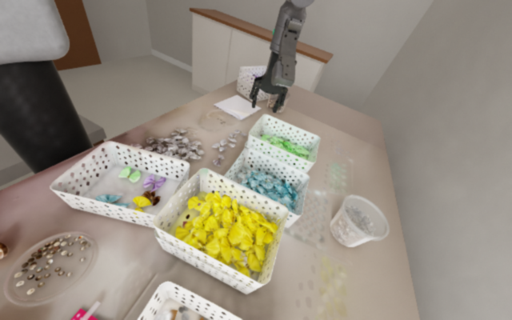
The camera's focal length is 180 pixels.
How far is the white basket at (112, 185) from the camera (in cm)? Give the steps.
Physical size ≈ 14.7 cm
Opposite edges: (110, 217), (128, 145)
Size in the image = √((128 - 110)² + (217 - 145)²) = 74 px
Distance = focal length · physical size / size in the image = 180 · 14.7 / 74 = 35.8 cm
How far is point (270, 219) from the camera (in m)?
0.36
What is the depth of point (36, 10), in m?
0.29
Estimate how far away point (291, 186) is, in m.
0.49
